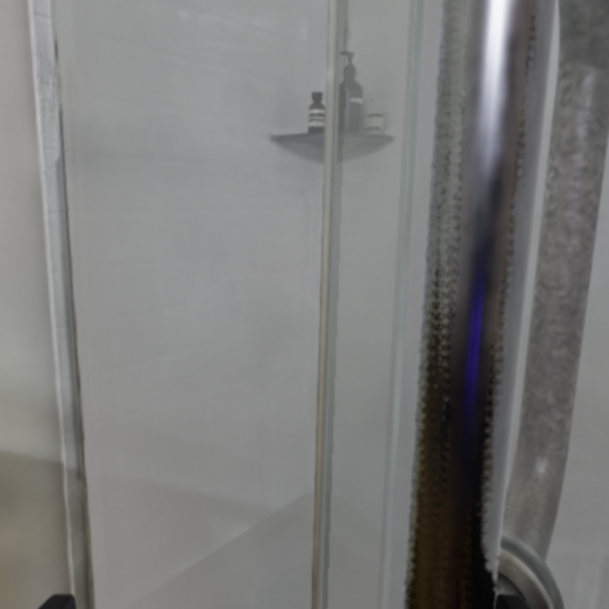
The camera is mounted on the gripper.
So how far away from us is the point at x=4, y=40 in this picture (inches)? 25.5 in
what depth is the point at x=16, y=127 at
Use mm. 690 mm
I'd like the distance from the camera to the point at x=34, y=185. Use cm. 73.0 cm
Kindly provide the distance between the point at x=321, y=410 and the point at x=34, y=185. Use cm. 78.5 cm
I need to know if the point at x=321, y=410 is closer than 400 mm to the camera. yes
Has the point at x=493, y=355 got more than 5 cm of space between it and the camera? yes
